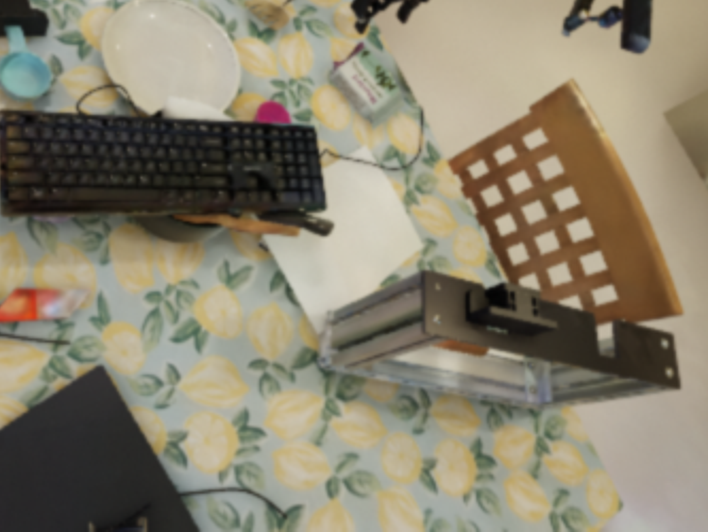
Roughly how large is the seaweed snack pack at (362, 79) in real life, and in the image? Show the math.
Real size ≈ 12.4 cm
Edges: (346, 59), (391, 115)
Size in the image = √((391 − 346)² + (115 − 59)²) = 72 px
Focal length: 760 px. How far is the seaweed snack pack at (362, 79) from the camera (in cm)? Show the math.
Depth = focal length × real size / size in the image = 760 × 12.4 / 72 = 130.9 cm
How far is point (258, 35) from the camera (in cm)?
128.3
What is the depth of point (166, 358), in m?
1.010
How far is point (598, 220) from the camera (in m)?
1.307
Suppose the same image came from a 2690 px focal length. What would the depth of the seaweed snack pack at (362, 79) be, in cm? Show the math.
Depth = focal length × real size / size in the image = 2690 × 12.4 / 72 = 463.3 cm
